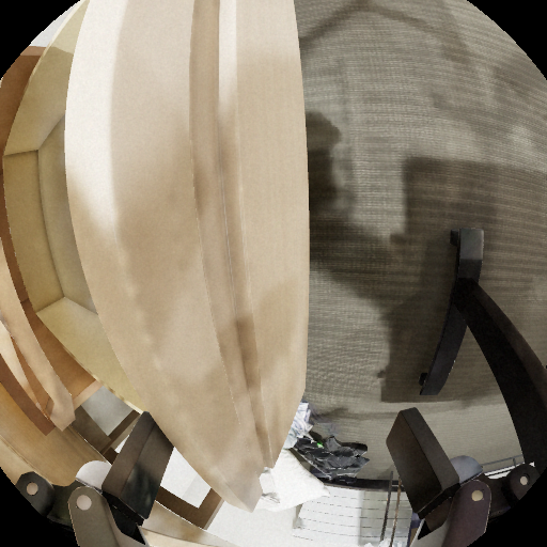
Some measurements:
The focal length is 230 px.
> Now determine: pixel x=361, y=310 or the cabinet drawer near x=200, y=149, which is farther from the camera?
pixel x=361, y=310
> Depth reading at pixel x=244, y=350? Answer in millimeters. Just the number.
87
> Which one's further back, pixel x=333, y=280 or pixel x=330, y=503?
pixel x=330, y=503
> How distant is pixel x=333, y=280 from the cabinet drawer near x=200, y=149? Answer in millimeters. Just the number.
700
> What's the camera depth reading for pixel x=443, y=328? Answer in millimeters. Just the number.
561
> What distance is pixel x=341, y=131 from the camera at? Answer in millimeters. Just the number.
541
